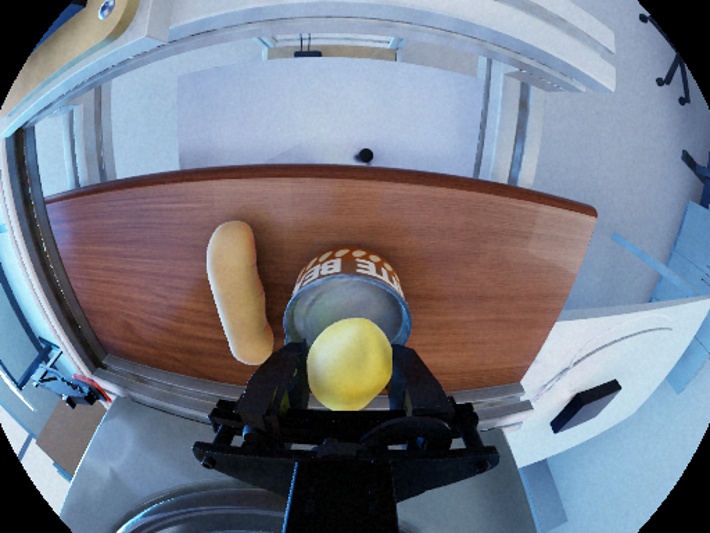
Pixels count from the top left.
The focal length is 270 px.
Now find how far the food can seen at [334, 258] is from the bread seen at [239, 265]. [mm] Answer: Roughly 48 millimeters
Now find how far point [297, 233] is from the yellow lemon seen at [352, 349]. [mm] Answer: Roughly 72 millimeters
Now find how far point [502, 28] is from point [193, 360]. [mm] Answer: Roughly 294 millimeters
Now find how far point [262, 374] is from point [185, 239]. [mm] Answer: Roughly 102 millimeters
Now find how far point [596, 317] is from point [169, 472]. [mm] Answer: Roughly 525 millimeters
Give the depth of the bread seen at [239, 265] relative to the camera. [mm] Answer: Roughly 119 millimeters
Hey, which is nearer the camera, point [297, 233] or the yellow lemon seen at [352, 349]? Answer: The yellow lemon seen at [352, 349]
